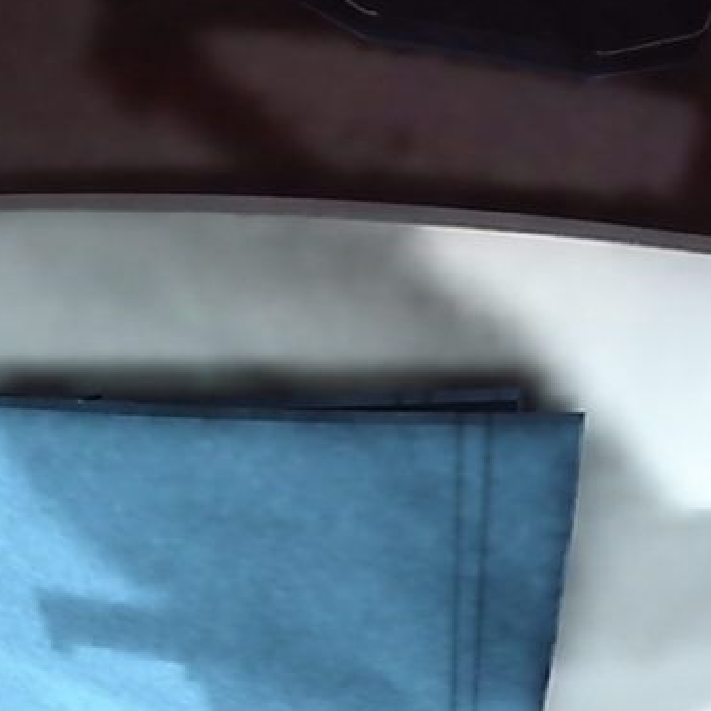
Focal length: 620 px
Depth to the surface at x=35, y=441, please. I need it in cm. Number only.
10.1
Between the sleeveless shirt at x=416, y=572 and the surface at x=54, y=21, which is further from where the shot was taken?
surface at x=54, y=21
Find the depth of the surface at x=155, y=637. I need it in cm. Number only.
11.3
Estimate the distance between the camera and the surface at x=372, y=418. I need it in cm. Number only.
9.1
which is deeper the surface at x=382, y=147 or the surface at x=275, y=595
surface at x=382, y=147
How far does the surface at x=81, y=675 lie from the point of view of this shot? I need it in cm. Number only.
12.3
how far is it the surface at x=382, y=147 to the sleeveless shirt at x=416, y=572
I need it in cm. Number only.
77.1
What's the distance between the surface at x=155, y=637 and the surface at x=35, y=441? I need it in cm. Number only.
4.6
